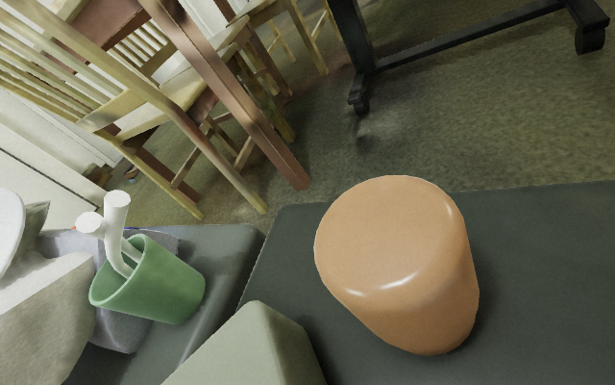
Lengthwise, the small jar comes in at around 76 millimeters.
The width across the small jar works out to 53 millimeters.
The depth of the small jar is 97 millimeters.
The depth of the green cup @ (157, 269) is 207 millimeters.
